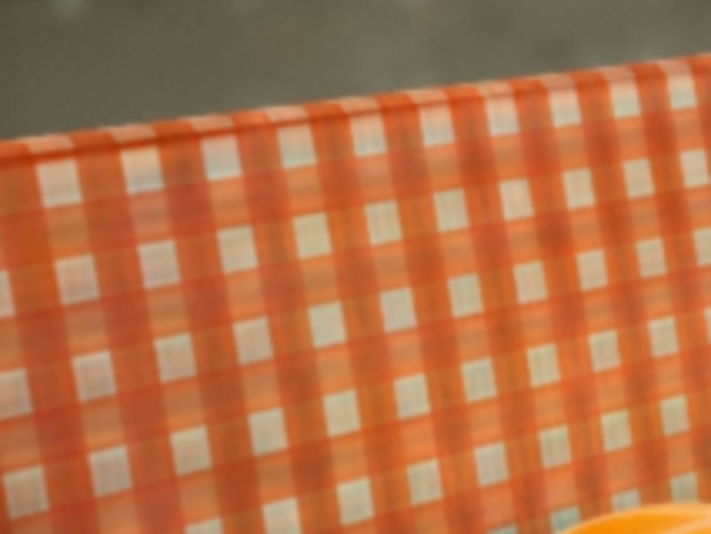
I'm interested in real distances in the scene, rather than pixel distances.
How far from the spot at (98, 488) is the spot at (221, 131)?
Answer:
About 4.4cm
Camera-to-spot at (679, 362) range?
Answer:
About 30.8cm
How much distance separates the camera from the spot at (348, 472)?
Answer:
About 27.7cm
